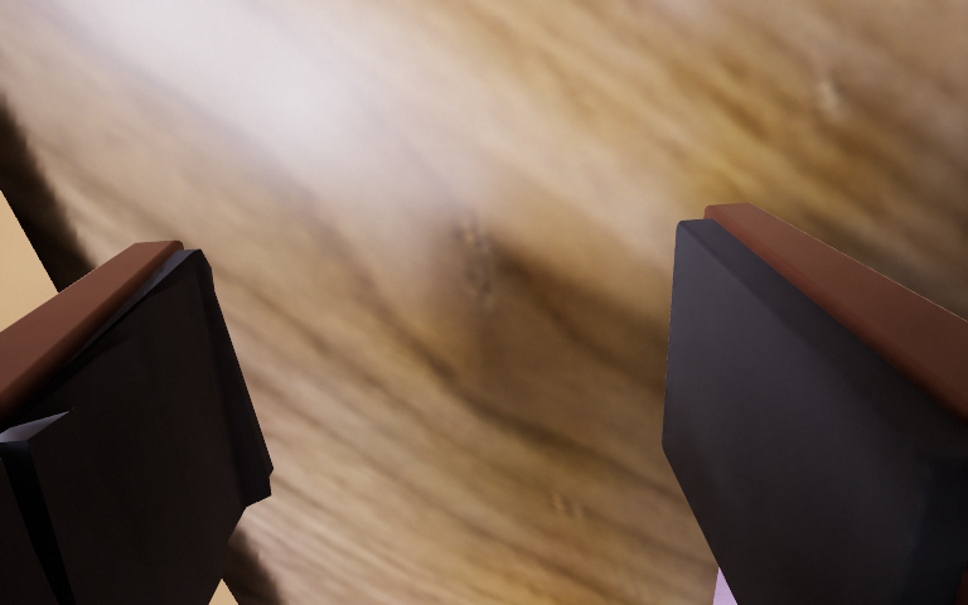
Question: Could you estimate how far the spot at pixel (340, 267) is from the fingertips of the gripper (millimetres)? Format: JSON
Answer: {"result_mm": 43}

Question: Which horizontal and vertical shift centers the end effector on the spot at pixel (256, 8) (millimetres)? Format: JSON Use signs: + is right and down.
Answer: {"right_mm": -26, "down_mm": -31}

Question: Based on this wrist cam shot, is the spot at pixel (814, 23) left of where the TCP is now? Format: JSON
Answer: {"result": false}

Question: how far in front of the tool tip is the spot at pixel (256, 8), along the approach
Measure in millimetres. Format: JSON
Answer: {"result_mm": 44}

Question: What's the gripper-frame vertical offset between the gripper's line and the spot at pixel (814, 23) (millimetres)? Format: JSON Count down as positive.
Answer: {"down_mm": -29}

